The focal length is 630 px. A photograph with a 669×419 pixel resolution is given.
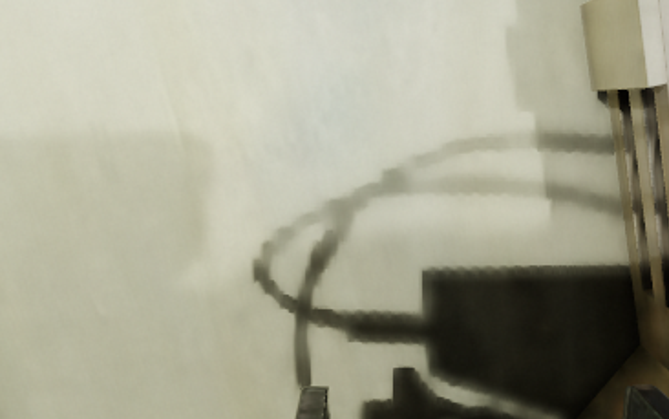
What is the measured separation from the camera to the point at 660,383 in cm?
21.5

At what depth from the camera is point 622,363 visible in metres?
0.242

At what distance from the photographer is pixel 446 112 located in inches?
9.14

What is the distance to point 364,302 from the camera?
0.246 metres

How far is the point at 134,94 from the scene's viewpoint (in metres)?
0.239

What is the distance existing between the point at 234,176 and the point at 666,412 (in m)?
0.164

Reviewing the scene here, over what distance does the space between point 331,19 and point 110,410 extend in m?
0.178

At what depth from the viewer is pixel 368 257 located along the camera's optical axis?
9.56 inches

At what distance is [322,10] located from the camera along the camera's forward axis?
230 mm

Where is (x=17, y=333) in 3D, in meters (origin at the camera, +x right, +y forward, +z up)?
(-0.126, 0.258, -0.050)

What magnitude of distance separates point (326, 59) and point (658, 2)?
0.109 m

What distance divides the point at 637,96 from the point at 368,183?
9.6cm

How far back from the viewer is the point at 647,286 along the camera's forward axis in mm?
227

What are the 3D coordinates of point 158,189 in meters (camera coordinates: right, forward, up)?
(-0.066, 0.244, 0.007)

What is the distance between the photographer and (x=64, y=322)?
256 millimetres

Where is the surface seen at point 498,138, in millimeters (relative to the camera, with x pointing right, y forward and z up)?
(60, 232, 26)

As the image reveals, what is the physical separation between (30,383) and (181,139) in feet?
0.391

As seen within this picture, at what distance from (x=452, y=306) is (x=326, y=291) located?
1.95 inches
